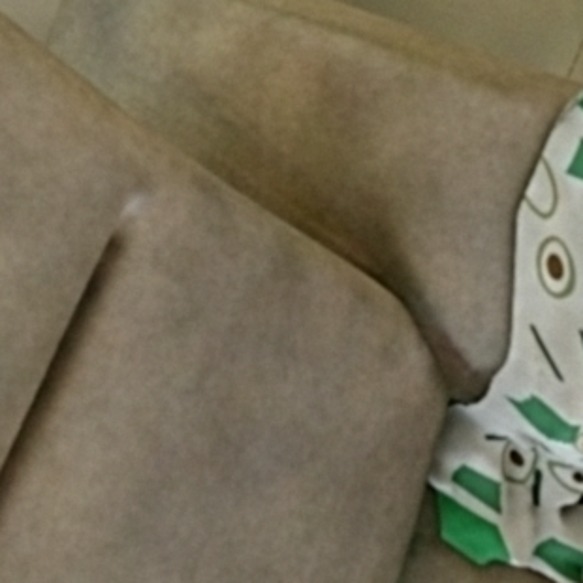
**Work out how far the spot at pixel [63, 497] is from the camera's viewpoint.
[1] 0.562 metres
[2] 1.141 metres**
[1] 0.562 metres

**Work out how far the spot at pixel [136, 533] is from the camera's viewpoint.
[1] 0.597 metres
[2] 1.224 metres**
[1] 0.597 metres

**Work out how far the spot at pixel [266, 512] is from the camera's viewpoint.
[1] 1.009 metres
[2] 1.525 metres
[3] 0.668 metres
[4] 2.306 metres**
[3] 0.668 metres

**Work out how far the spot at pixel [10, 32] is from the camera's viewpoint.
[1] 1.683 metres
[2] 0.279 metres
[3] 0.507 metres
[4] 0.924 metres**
[3] 0.507 metres

